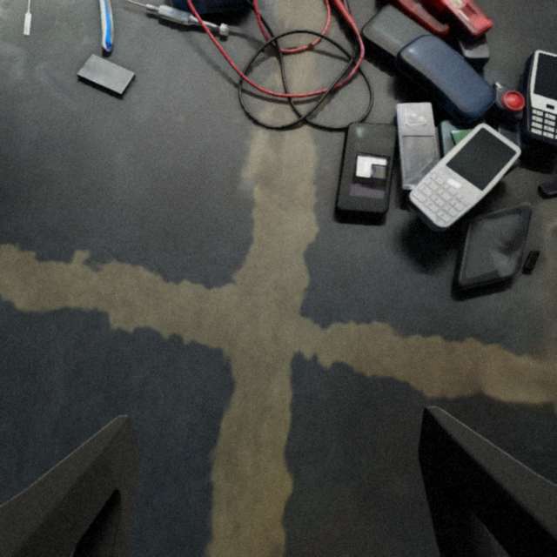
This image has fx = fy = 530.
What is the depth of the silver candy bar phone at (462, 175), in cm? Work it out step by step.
Actual size ≈ 5.6 cm
Edge pixels: (444, 157), (483, 197)
Size in pixels = √((483 - 444)² + (197 - 157)²) = 56 px
Distance from the camera = focal length × actual size / size in pixels = 530 × 5.6 / 56 = 53.0 cm
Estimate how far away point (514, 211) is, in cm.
56.1
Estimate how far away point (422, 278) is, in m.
0.549
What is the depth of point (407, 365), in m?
0.525
